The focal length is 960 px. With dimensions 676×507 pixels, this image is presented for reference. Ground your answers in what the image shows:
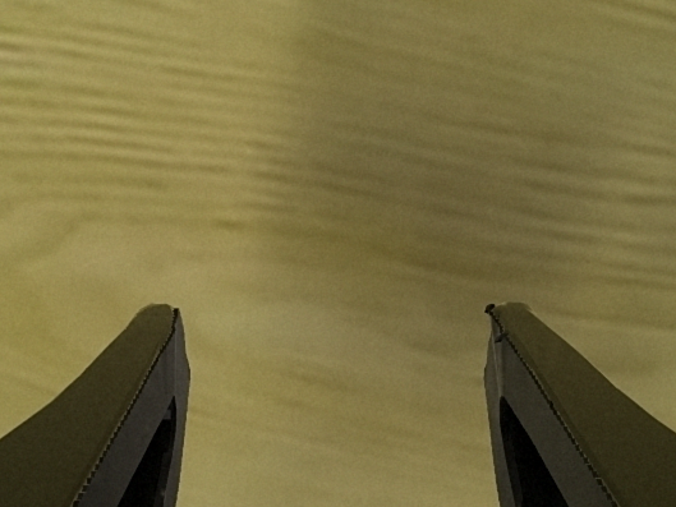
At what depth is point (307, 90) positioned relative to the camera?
247mm

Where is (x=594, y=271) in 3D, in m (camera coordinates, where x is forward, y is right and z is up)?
(0.283, 0.076, -0.005)

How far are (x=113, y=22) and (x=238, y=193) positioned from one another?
57mm

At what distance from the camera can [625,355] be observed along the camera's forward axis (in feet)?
0.993

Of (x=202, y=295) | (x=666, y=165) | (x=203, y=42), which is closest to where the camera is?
(x=203, y=42)

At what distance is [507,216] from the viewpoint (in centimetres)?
27.1

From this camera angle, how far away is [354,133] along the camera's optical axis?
0.835 feet

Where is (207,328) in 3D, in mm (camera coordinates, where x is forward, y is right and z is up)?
(292, -40, -23)

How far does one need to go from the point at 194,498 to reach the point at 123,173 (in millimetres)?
132

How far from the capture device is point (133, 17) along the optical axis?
0.234 metres

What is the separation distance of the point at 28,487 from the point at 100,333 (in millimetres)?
214

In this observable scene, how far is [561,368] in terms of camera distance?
108mm

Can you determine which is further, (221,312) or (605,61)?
(221,312)

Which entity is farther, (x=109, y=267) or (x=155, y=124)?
(x=109, y=267)

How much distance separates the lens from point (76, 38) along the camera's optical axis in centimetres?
23.7

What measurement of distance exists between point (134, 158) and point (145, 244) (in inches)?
1.10

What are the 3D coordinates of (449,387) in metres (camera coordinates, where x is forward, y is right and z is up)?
(0.308, 0.036, -0.043)

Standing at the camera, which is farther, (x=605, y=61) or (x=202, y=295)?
(x=202, y=295)

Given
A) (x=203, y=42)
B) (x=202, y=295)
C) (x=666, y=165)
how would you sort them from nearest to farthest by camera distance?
(x=203, y=42) < (x=666, y=165) < (x=202, y=295)

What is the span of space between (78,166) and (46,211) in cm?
1.8

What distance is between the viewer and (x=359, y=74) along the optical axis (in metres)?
0.245

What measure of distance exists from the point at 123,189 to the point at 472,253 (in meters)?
0.101

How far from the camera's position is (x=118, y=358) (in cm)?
11.1
